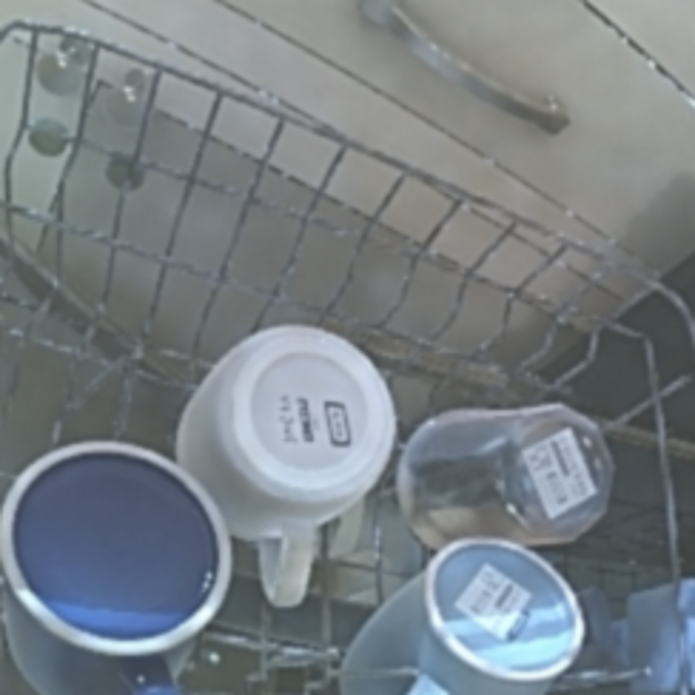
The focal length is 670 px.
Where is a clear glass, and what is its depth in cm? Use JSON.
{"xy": [551, 499], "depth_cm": 27.9}
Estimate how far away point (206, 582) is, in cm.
21.2
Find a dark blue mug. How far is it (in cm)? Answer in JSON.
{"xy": [152, 582], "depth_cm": 20.3}
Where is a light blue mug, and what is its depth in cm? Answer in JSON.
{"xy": [477, 648], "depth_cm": 24.2}
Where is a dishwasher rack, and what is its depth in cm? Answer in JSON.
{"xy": [667, 628], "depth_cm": 31.6}
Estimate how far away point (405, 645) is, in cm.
25.2
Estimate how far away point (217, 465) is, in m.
0.271
